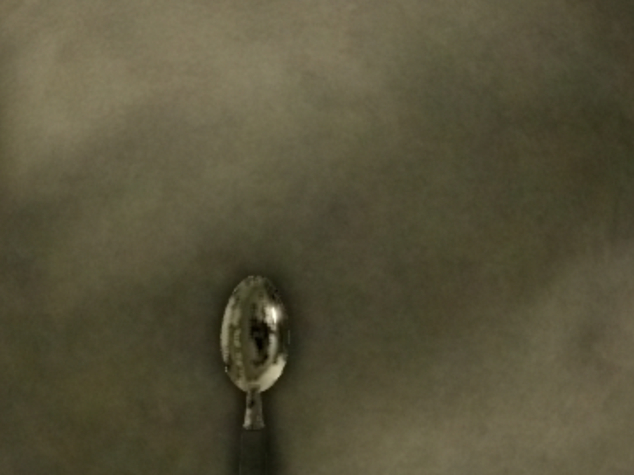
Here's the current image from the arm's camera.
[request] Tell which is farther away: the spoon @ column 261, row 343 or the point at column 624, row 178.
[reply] I'd go with the point at column 624, row 178.
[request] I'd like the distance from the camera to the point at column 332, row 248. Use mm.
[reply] Its depth is about 195 millimetres.
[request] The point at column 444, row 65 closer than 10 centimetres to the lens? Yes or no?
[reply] No
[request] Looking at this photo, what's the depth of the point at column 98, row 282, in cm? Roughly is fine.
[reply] The point at column 98, row 282 sits about 18 centimetres away.
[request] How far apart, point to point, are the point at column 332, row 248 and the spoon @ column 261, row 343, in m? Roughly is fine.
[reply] Straight line: 0.05 metres.
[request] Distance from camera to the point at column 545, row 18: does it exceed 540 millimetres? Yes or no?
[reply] No
